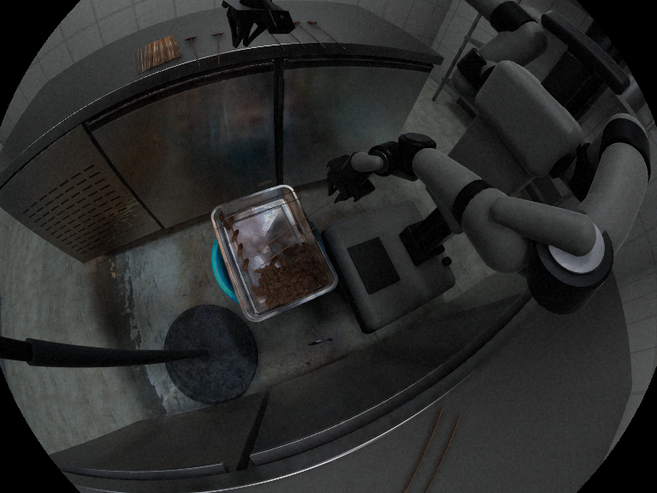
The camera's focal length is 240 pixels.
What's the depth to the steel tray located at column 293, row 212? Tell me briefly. Roughly 32.0 inches.
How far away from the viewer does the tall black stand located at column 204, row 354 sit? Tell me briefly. 30.1 inches.
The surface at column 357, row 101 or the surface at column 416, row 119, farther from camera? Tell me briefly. Probably the surface at column 416, row 119.
